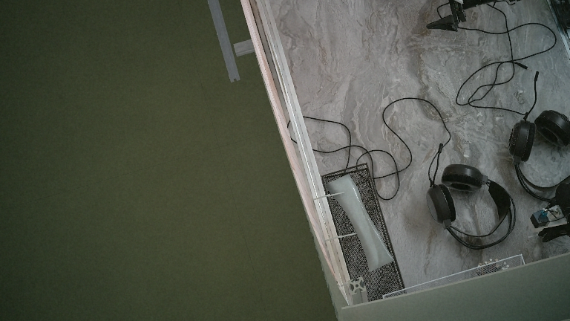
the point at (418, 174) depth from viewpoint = 4.40 m
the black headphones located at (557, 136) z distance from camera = 4.32 m
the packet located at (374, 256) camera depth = 3.95 m
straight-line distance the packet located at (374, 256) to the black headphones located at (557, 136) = 0.66 m
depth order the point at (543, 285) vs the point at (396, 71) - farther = the point at (396, 71)
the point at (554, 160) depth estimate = 4.38 m
